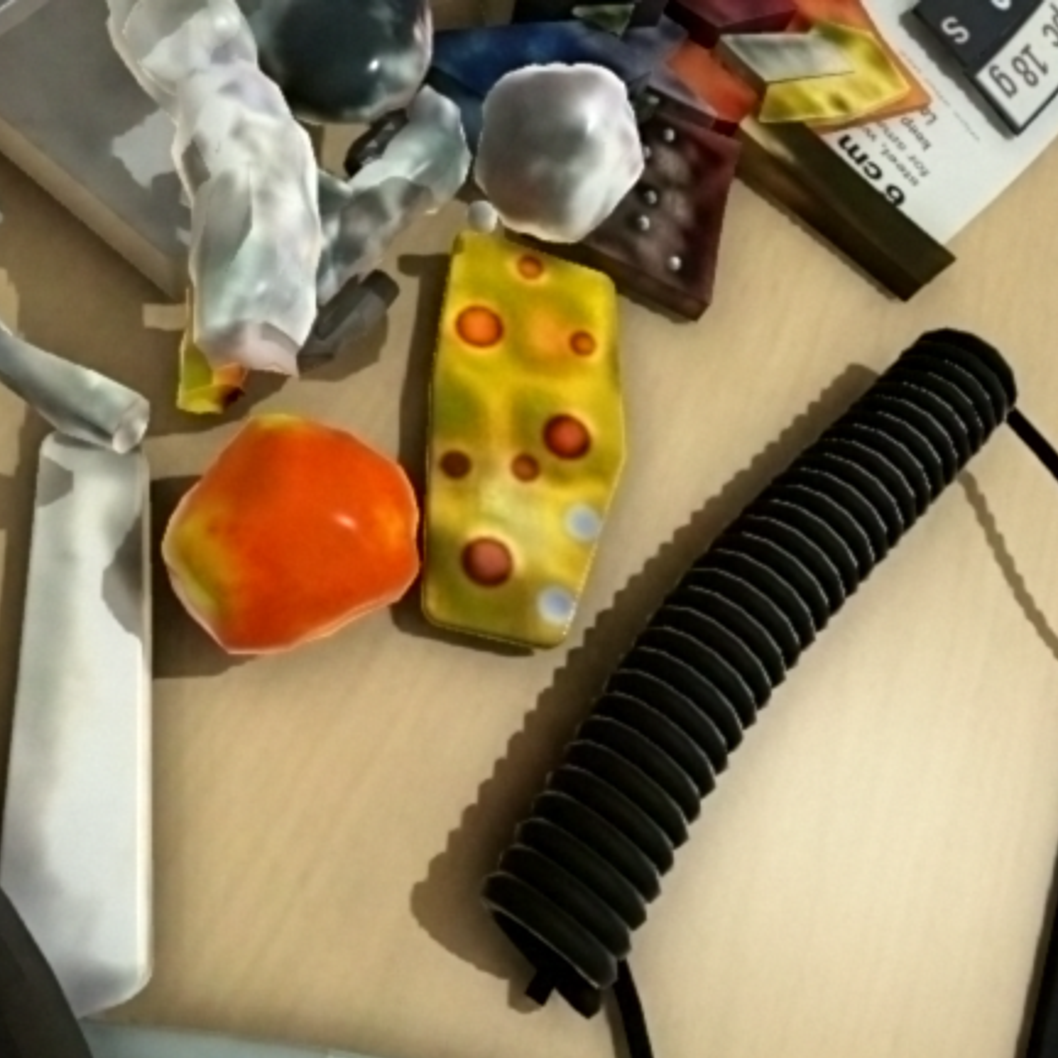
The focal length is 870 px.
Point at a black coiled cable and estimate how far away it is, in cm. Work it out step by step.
Position in the image: (904, 439)
Endpoints: (663, 595), (785, 679)
Size in pixels = sqrt((785 - 663)**2 + (679 - 595)**2) = 148 px
True size ~ 2.7 cm
Depth = focal length * true size / size in pixels = 870 * 2.7 / 148 = 15.9 cm
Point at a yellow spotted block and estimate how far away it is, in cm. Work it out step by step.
Position in the image: (527, 520)
Endpoints: (429, 437), (624, 445)
Size in pixels = sqrt((624 - 429)**2 + (445 - 437)**2) = 195 px
True size ~ 3.9 cm
Depth = focal length * true size / size in pixels = 870 * 3.9 / 195 = 17.4 cm
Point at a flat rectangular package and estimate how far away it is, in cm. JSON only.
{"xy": [1032, 69], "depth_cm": 23.5}
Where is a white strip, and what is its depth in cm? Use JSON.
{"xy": [79, 887], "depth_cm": 12.7}
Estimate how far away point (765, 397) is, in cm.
19.4
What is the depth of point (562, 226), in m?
0.13
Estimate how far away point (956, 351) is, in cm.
18.3
